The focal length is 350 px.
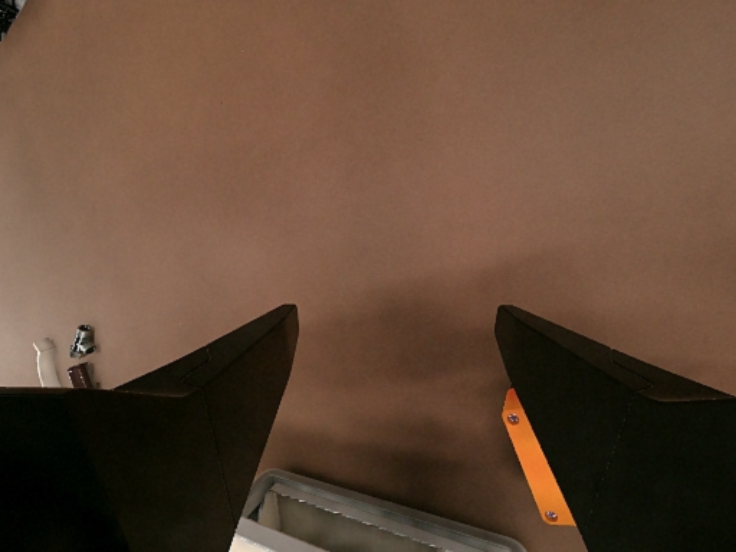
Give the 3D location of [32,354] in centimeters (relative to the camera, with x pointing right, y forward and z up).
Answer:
(-72.2, 75.0, -16.9)

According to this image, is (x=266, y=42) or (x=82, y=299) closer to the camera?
(x=266, y=42)

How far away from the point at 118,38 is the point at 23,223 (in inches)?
17.65

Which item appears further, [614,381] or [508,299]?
[508,299]

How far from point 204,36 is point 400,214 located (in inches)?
11.39

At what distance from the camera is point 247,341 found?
79mm

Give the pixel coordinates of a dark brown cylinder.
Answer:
(82, 380)

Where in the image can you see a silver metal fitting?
(76, 350)

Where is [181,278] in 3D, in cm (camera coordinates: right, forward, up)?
(-24.5, 45.8, -0.3)

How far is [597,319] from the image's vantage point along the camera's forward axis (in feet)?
0.805

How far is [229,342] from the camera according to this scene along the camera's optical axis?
7.8 cm

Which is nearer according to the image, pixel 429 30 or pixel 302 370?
pixel 429 30

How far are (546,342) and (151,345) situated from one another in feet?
1.903

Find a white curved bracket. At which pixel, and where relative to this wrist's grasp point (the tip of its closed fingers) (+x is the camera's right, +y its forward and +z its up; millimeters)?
(46, 371), offset (-647, 582, -176)

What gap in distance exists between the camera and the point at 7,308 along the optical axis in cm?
76.9

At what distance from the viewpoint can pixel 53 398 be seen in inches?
1.40

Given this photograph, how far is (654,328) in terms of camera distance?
0.757ft

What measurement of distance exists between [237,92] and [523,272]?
12.89 inches

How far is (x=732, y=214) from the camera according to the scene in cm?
20.4

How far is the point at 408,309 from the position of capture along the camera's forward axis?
31.2 cm
